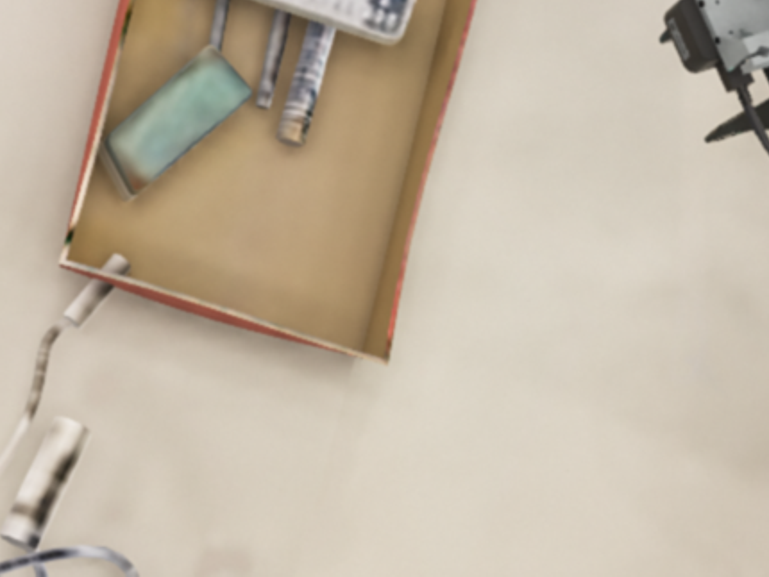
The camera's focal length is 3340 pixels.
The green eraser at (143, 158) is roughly 0.04m across.
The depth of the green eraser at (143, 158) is 2.18m.
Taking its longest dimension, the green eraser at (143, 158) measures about 0.11m.
